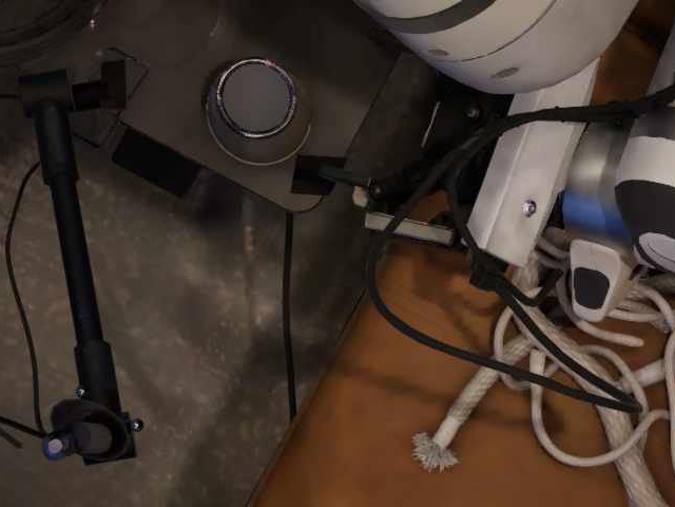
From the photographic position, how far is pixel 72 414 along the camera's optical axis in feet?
5.565

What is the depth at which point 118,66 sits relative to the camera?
5.893ft

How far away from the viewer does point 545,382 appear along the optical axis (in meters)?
1.600

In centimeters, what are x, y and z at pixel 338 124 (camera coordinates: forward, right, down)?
(202.1, 0.0, -8.5)

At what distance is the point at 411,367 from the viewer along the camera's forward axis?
2028mm

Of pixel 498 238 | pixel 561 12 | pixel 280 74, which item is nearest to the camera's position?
pixel 561 12

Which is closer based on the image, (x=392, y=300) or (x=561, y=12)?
(x=561, y=12)

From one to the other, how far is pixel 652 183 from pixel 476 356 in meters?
0.156

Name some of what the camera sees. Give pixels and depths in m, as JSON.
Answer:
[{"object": "grey cup", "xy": [268, 123], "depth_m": 1.952}, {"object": "braided white rope", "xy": [432, 450], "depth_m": 2.000}]

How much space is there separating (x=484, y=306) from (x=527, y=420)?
0.080 metres

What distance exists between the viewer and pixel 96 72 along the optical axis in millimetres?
2013

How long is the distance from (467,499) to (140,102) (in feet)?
1.106

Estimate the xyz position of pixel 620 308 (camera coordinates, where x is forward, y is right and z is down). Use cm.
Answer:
(202.6, 18.7, 3.7)

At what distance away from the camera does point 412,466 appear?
201.2 centimetres

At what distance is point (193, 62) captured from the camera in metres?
2.027

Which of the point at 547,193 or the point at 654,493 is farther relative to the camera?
the point at 654,493

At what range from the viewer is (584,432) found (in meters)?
2.022

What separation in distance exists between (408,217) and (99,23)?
242 mm
